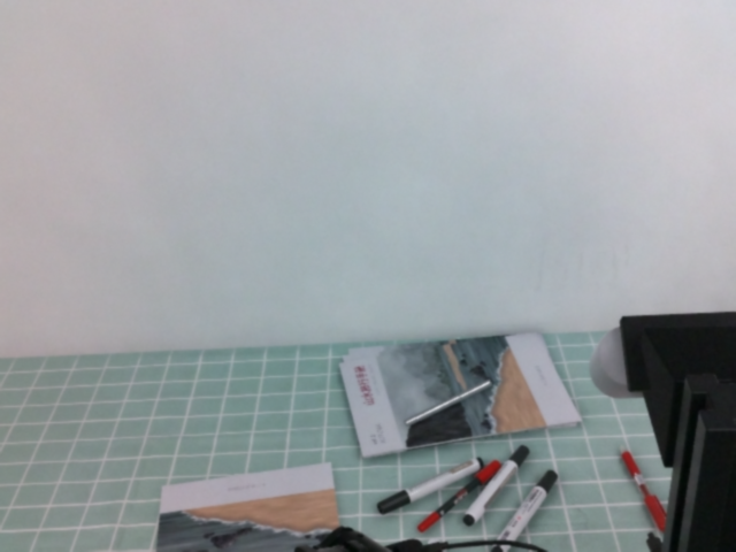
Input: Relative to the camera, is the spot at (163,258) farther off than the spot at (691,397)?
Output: Yes
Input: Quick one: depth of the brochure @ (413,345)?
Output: The camera is 1.36 m from the brochure @ (413,345).
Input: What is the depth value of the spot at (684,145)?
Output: The spot at (684,145) sits about 1.22 m away.
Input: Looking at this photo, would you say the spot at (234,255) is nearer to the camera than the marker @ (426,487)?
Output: No
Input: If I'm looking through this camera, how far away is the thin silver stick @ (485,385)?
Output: 1.25 m, roughly.
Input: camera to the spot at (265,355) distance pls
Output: Its depth is about 1.37 m.
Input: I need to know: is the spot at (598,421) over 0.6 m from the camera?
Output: Yes
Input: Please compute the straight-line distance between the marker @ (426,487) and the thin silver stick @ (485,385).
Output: I'd say 0.20 m.
